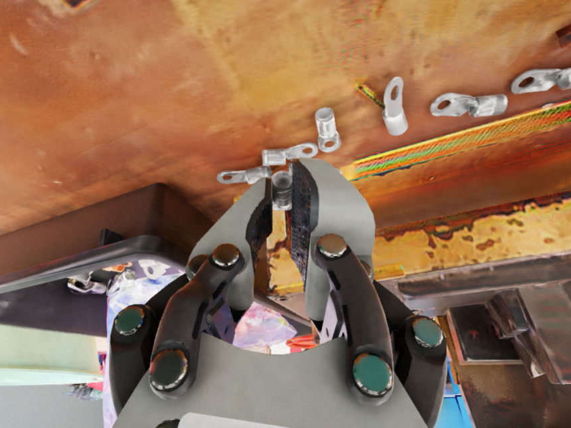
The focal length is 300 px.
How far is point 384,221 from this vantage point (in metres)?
0.25

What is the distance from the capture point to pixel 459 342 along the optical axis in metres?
0.17

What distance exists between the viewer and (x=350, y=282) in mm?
75

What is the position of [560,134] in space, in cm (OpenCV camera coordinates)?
(15.4, -4.5, 17.1)

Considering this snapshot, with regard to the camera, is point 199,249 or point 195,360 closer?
point 195,360

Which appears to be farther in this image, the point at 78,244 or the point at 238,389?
the point at 78,244

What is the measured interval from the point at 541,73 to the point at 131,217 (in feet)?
0.78

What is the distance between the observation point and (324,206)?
0.291 feet

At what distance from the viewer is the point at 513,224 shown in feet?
0.50

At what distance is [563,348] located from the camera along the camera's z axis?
0.418ft

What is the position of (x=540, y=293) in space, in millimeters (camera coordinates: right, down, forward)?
(116, 36, 138)

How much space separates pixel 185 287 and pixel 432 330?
0.07m

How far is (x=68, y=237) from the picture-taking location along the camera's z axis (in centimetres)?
20.1

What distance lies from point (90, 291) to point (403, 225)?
13.81 inches

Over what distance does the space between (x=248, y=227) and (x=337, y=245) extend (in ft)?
0.12

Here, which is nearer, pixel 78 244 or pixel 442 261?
pixel 442 261

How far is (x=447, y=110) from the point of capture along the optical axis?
164 millimetres
